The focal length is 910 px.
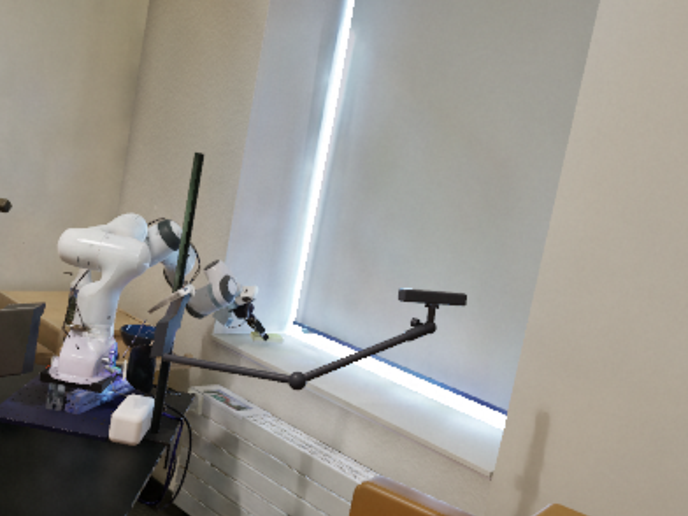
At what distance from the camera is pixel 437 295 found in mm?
2122

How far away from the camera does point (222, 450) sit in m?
3.091

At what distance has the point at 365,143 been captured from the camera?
132.31 inches

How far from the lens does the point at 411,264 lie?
10.425ft

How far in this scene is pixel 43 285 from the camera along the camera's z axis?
370.5cm

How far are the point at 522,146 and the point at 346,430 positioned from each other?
1.049 m

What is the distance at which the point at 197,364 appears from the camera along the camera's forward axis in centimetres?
219.7

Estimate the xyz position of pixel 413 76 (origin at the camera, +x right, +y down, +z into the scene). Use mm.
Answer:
(243, -637, 3206)

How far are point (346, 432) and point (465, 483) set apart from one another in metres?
0.476

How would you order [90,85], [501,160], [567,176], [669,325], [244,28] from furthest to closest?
[90,85]
[244,28]
[501,160]
[567,176]
[669,325]

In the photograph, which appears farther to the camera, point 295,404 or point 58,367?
point 295,404

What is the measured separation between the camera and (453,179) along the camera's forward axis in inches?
120.45

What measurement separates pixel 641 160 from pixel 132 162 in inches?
89.44

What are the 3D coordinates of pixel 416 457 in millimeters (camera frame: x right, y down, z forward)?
(212, 579, 2637)

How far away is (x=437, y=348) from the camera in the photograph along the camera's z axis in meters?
3.080

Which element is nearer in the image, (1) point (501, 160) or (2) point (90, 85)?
(1) point (501, 160)

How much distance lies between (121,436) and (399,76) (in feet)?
5.446

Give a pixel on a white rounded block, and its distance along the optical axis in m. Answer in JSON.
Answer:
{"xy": [127, 423], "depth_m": 2.248}
